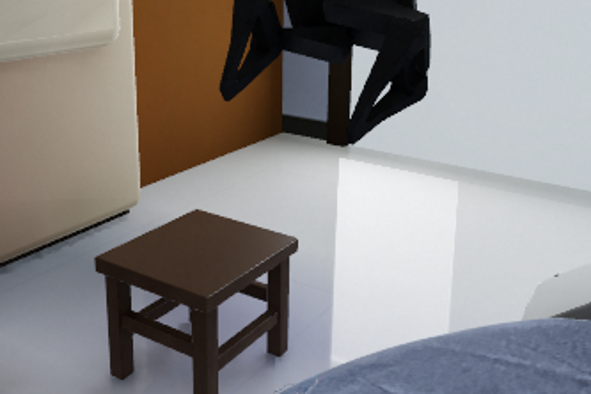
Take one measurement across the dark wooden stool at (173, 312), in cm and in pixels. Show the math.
Real span: about 42.0 cm
Opposite edges: (106, 305), (289, 325)
Apparent span = sqrt((289 - 106)^2 + (325 - 305)^2) = 184 px
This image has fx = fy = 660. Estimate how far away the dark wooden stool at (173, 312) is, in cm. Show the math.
Distance = focal length * real span / apparent span = 660 * 42.0 / 184 = 150.7 cm
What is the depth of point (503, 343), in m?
0.626
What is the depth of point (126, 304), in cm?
145.7
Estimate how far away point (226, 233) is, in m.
1.557
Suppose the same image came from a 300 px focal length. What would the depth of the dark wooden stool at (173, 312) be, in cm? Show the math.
Distance = focal length * real span / apparent span = 300 * 42.0 / 184 = 68.5 cm
